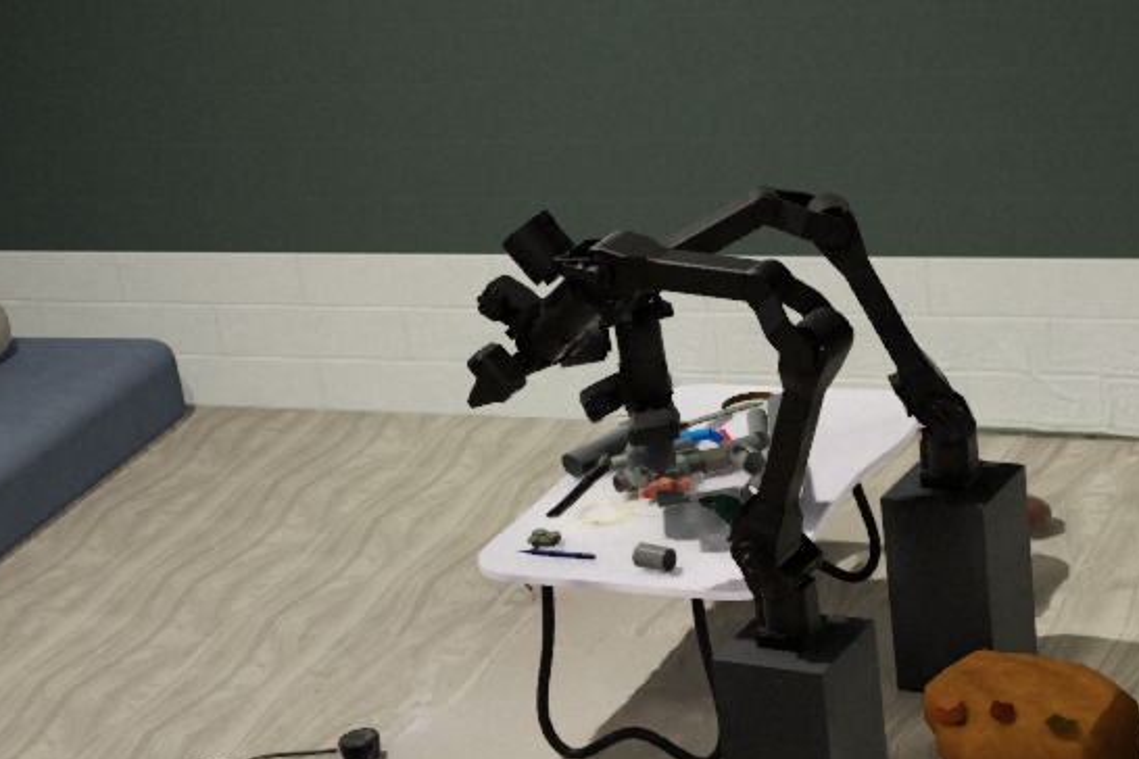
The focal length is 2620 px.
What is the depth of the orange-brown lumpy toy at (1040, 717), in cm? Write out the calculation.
True span ≈ 25.3 cm
Edge pixels: (932, 730), (1138, 707)
Apparent span = sqrt((1138 - 932)^2 + (730 - 707)^2) = 207 px
Depth = focal length * true span / apparent span = 2620 * 25.3 / 207 = 320.2 cm
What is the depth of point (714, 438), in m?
3.52
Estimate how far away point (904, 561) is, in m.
3.34
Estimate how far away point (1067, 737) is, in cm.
310.1
